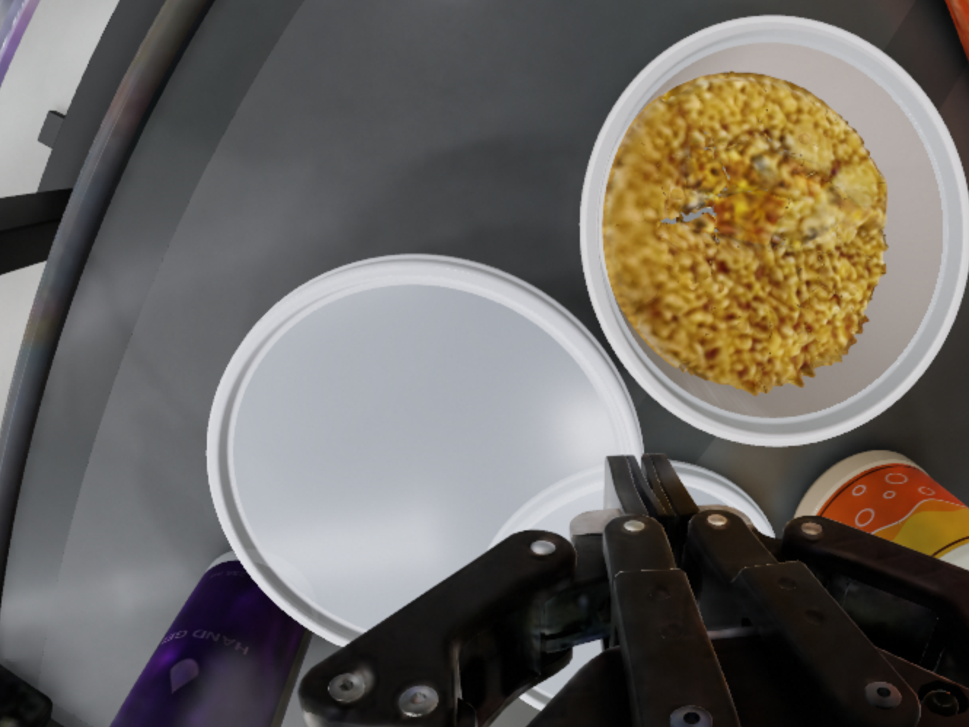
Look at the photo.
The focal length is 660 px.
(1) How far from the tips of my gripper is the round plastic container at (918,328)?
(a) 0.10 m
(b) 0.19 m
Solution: a
